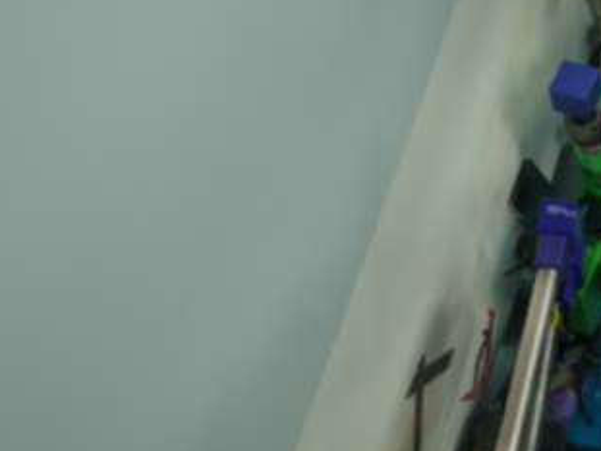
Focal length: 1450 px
1. Camera-to-surface at (308, 237) range, in cm?
120.4 cm
2. Is the separation between the surface at (312, 184) and the camera under 60 cm?
no
3. Which of the surface at (317, 277) or the surface at (12, 6) is the shorter distance from the camera?
the surface at (12, 6)
4. Answer this for the image: the surface at (304, 219) closer to the camera than the surface at (64, 330)?
no
5. What's the range from the camera to the surface at (246, 382), in cm?
113.8 cm
6. What is the Euclidean distance between the surface at (64, 330) and the surface at (246, 382), in cm?
27.6 cm
7. Can you measure the surface at (304, 219) to the surface at (312, 184), in cm?
3.0 cm
8. Please estimate how far the surface at (308, 237) lies from the surface at (317, 277). In cm, please.
4.8 cm
